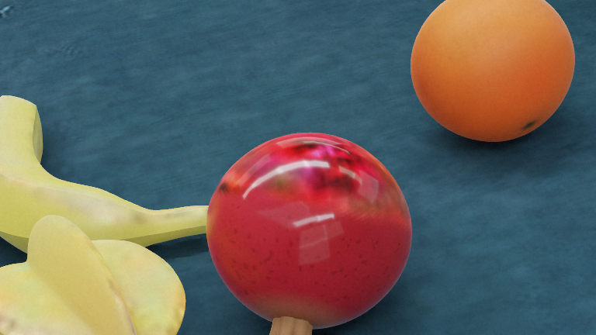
[INFO] camera-to-orange at (527, 60) distance: 0.599 meters.
[INFO] depth reading for the spot at (323, 314): 0.491 meters.
[INFO] the spot at (355, 253) range from camera: 0.479 meters.
[INFO] camera depth of the spot at (202, 212): 0.591 meters.
